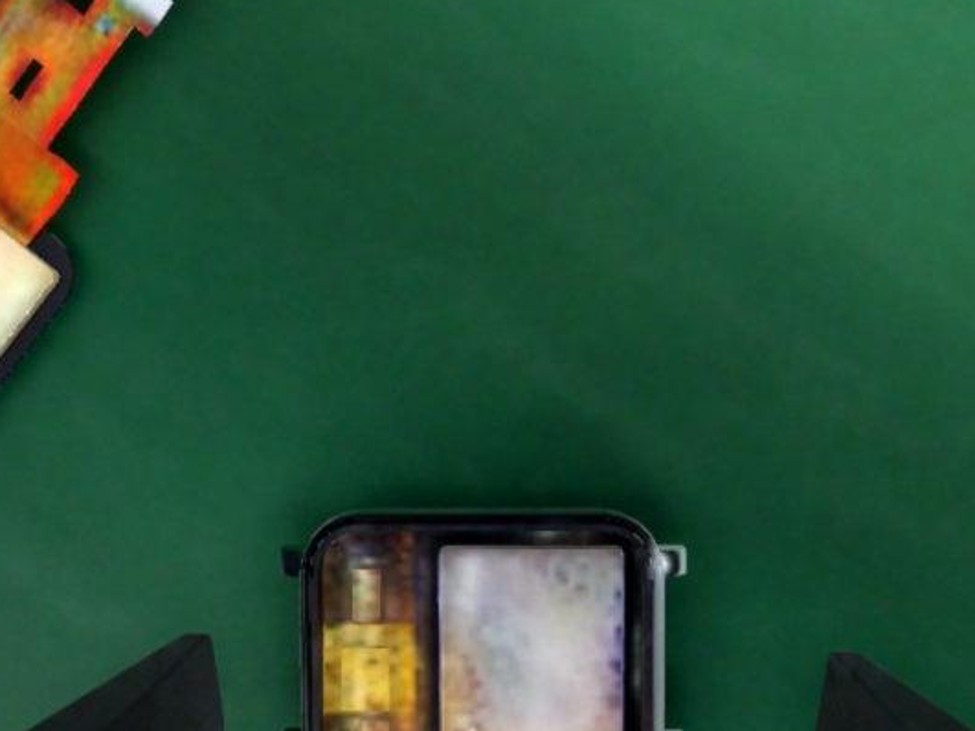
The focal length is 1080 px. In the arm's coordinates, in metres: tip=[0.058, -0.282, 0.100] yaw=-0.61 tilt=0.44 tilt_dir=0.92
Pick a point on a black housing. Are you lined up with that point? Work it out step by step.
Black housing: pixel (403, 625)
Going straight down, the gripper lands at: (513, 639)
Offset right in the picture ≈ -0.014 m
Offset up in the picture ≈ 0.001 m
Picture right, in the arm's axes = (cos(yaw), sin(yaw)) = (cos(-0.61), sin(-0.61)) = (0.820, -0.573)
Picture up, in the arm's axes = (-sin(yaw), cos(yaw)) = (0.573, 0.820)
Move = offset right · picture right + offset up · picture up = -0.014 · (0.820, -0.573) + 0.001 · (0.573, 0.820) = (-0.011, 0.009) m
Goal = tip + move = (0.058, -0.282) + (-0.011, 0.009) = (0.047, -0.273) m
Distance to move = √((-0.011)² + 0.009²) = 0.014 m
Lined up (within 0.02 m)? 0.014 < 0.02, so yes
